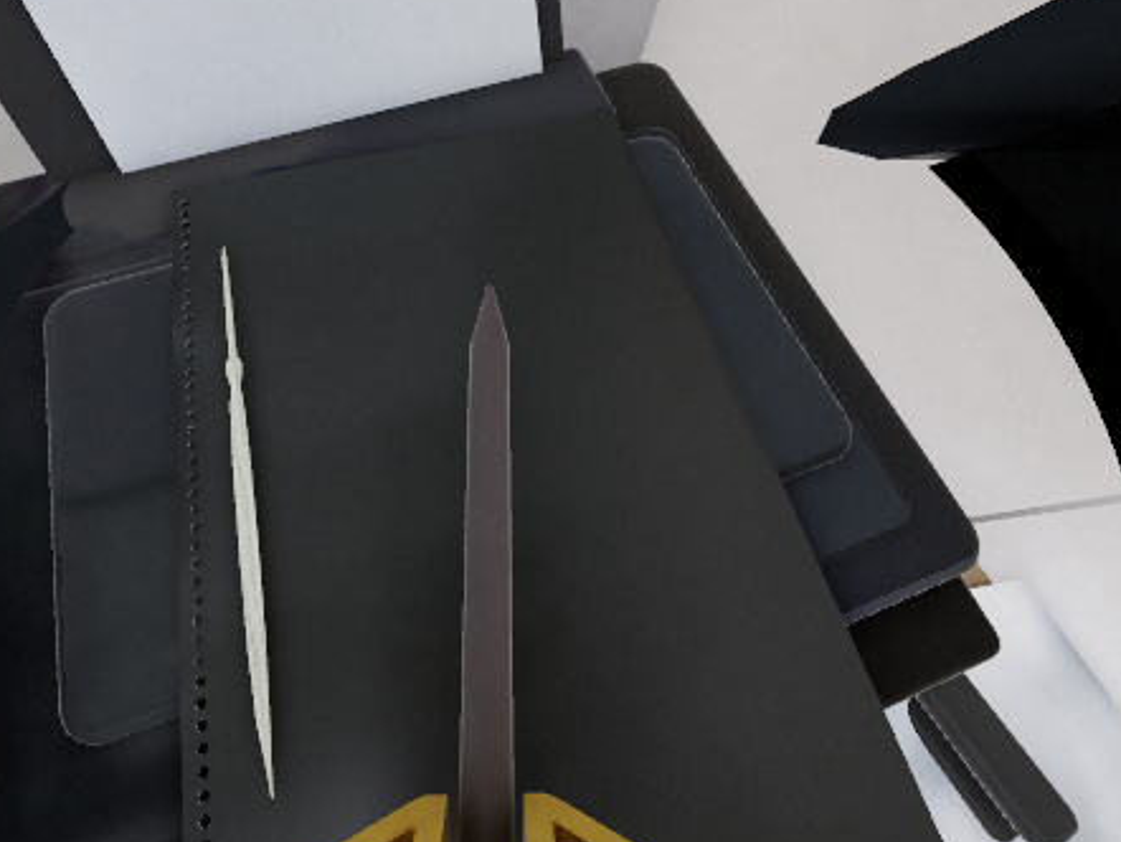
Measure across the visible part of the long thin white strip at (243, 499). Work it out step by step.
True size ≈ 19.0 cm
Endpoints: (223, 248), (268, 790)
Apparent size = √((268 − 223)² + (790 − 248)²) = 544 px
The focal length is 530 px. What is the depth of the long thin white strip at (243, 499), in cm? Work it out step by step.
Depth = focal length × true size / apparent size = 530 × 19.0 / 544 = 18.5 cm
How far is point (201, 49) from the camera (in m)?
0.230
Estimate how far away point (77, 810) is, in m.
0.157
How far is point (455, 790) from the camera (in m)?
0.155
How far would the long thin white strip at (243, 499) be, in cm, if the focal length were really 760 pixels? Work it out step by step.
Depth = focal length × true size / apparent size = 760 × 19.0 / 544 = 26.5 cm
